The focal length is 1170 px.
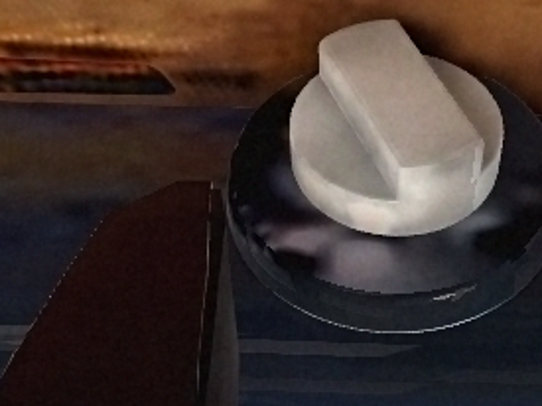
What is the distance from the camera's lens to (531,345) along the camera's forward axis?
145 millimetres

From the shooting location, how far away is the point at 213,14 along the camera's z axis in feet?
0.522

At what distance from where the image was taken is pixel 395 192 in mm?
139

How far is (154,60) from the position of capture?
0.546ft

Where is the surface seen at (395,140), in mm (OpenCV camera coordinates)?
(15, -7, 137)

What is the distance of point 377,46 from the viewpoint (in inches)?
5.84

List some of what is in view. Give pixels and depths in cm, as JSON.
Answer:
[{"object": "stove knob", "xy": [359, 164], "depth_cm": 14.3}]

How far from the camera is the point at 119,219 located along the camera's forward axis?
0.113 m

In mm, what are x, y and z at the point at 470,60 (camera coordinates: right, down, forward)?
(28, -20, 161)

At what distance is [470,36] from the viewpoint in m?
0.157

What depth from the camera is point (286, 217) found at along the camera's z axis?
14.8 centimetres
